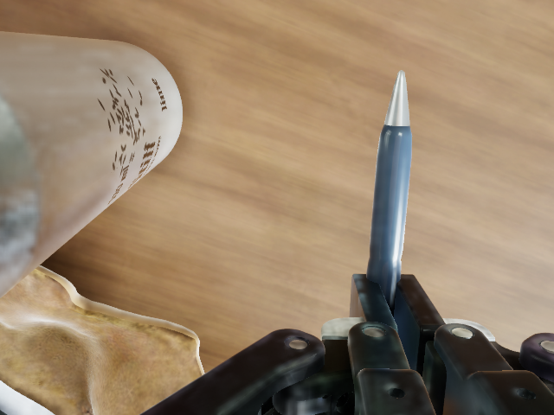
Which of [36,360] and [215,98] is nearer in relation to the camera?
[215,98]

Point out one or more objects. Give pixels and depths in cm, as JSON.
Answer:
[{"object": "blue pen", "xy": [382, 241], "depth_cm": 15.4}]

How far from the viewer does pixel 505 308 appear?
25.5cm

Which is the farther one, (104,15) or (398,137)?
(104,15)

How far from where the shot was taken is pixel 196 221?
0.806ft

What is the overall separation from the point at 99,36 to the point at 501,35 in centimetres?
16.9

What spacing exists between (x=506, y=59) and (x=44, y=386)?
0.258 m

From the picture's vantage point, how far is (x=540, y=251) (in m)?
0.247

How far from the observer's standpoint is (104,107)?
0.133 m

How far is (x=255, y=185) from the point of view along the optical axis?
24.0 centimetres

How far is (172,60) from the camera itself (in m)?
0.226

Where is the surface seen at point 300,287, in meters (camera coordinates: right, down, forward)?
(0.011, 0.038, 0.254)

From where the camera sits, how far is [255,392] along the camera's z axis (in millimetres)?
100

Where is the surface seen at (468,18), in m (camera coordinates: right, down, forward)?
(0.080, -0.079, 0.219)

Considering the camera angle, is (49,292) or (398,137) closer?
(398,137)

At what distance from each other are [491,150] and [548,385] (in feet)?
0.466

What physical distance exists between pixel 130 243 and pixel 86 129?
0.451ft

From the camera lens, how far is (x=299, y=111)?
231 mm
